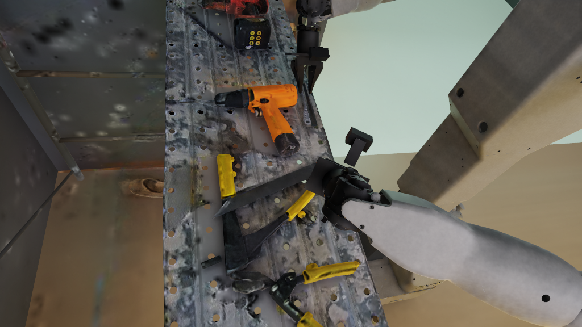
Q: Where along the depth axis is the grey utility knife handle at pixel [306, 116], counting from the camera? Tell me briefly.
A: Estimated at 0.854 meters.
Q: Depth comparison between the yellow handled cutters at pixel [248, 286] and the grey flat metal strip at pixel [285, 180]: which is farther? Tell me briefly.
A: The grey flat metal strip.
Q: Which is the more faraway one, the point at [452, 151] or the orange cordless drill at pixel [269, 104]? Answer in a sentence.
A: The farther one is the point at [452, 151].
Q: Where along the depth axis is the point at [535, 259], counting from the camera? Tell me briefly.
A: Roughly 0.442 meters.
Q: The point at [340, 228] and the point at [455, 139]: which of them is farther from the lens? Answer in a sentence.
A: The point at [455, 139] is the more distant one.
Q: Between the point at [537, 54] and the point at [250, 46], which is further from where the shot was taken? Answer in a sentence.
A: It's the point at [250, 46].
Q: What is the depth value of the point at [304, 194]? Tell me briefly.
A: Close to 0.707 meters.
